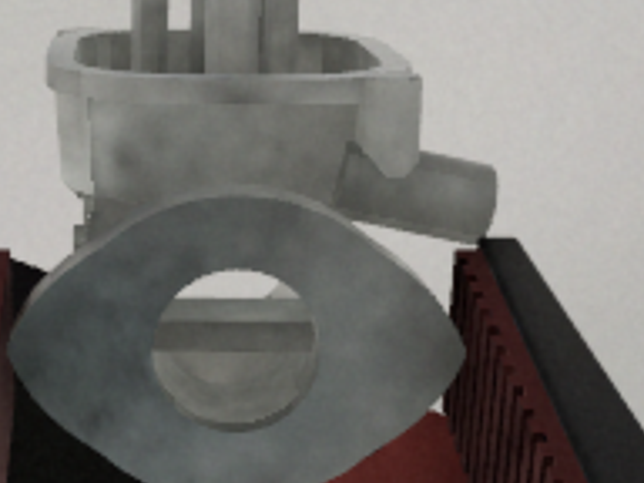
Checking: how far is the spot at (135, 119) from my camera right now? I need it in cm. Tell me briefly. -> The camera is 19.3 cm from the spot at (135, 119).
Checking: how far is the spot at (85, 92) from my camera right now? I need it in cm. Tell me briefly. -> The camera is 19.3 cm from the spot at (85, 92).
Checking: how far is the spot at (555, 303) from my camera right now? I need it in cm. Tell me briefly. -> The camera is 18.6 cm from the spot at (555, 303).
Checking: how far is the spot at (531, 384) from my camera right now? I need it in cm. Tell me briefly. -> The camera is 17.2 cm from the spot at (531, 384).
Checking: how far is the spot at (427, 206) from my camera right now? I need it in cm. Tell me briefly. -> The camera is 19.8 cm from the spot at (427, 206).
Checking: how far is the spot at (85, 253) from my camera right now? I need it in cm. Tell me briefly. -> The camera is 18.8 cm from the spot at (85, 253).
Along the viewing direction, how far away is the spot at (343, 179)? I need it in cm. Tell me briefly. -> Somewhere near 19.5 cm.
